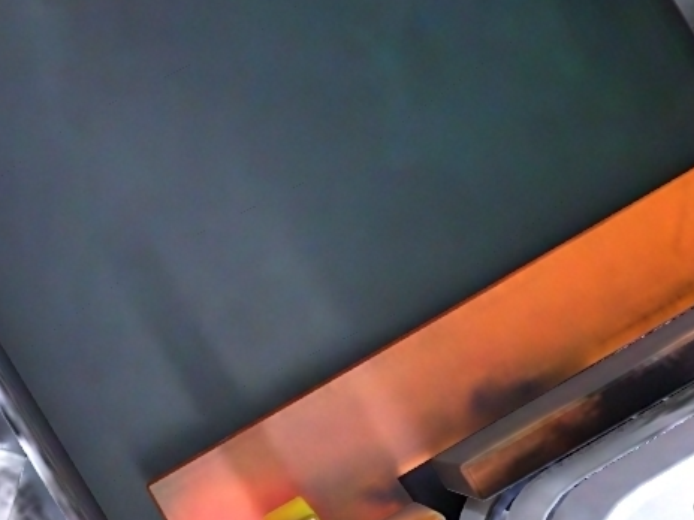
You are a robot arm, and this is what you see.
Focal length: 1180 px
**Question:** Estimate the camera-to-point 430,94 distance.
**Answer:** around 25.7 centimeters

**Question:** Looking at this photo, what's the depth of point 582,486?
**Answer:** around 18.2 centimeters

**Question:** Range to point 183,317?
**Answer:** around 24.6 centimeters

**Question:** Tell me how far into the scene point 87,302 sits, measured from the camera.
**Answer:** around 24.5 centimeters

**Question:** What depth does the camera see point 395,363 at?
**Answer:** around 23.9 centimeters

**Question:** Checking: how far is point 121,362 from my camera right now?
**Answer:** around 24.4 centimeters

